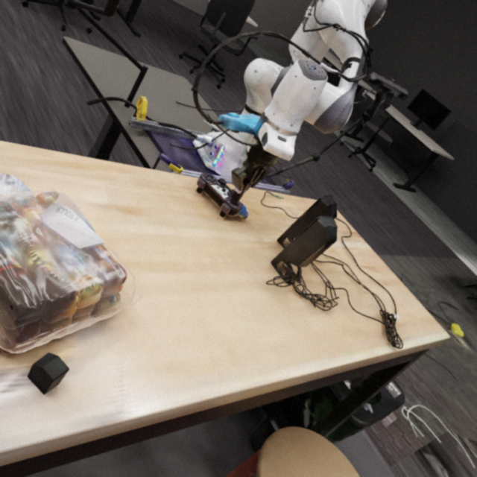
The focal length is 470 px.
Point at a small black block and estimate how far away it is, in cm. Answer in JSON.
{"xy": [48, 378], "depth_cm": 54.8}
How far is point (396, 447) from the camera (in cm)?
244.8
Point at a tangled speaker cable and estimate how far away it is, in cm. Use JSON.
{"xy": [393, 337], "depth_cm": 114.6}
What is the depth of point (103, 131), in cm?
207.6
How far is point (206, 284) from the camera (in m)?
0.905
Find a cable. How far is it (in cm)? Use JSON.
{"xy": [303, 294], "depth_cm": 106.7}
